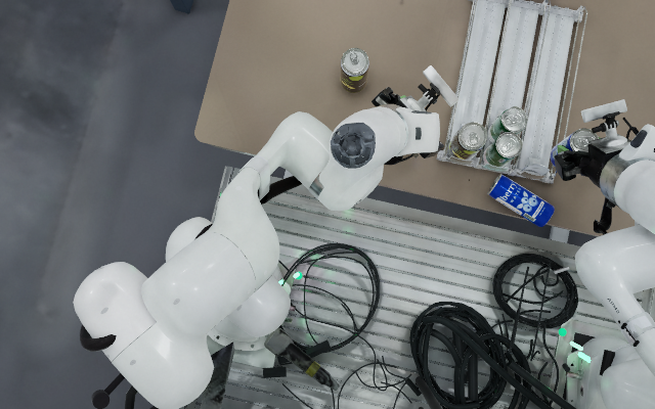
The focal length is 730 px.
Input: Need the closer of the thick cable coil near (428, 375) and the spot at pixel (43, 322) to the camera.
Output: thick cable coil near (428, 375)
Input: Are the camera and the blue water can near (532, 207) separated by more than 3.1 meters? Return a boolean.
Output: false
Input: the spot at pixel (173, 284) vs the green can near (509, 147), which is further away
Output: green can near (509, 147)
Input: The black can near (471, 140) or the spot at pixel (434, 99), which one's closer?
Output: spot at pixel (434, 99)
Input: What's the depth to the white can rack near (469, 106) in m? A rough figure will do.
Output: 1.6
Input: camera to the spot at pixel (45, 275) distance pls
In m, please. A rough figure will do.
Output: 2.4
